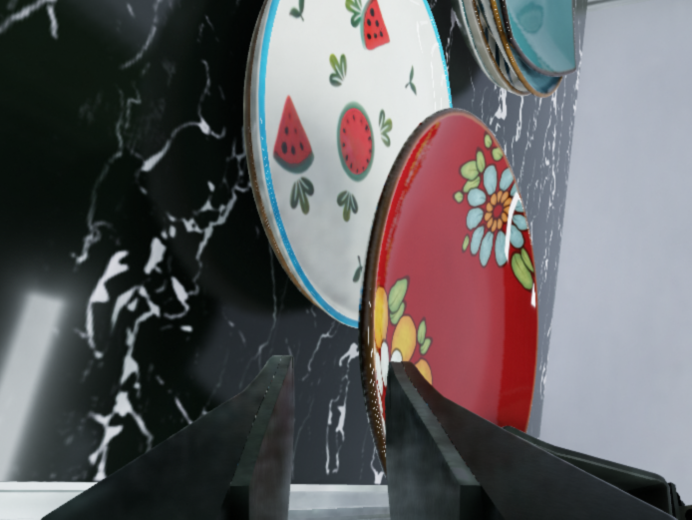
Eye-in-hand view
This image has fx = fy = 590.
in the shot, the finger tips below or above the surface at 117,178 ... below
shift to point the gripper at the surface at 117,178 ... 8.0cm left, then 6.0cm up
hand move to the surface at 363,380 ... 0.8cm right, then 0.0cm up, then 3.0cm forward
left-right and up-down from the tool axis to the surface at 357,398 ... 2.1cm right, then 7.0cm down
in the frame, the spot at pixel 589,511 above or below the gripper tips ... below
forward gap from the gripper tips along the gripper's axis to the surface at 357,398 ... 22.4cm
